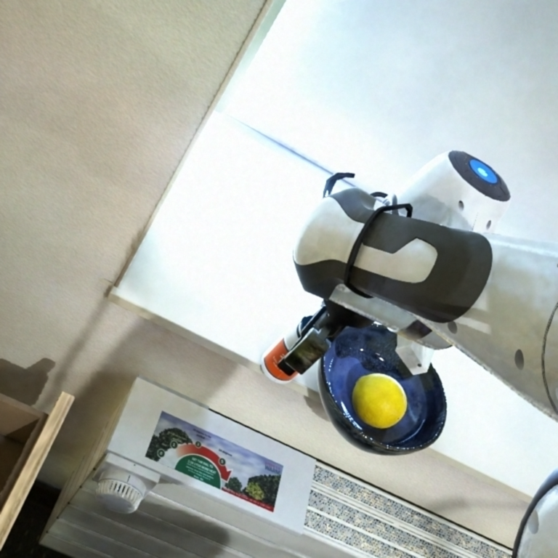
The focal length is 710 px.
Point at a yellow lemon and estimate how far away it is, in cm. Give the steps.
Location: (387, 403)
Opposite edges: (352, 401), (406, 401)
Size in pixels = 406 - 352 = 54 px
Physical size ~ 7.0 cm
Depth = focal length * physical size / size in pixels = 710 * 7.0 / 54 = 92.0 cm
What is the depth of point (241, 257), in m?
1.02
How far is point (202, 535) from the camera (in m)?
1.08
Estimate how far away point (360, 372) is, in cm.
97.9
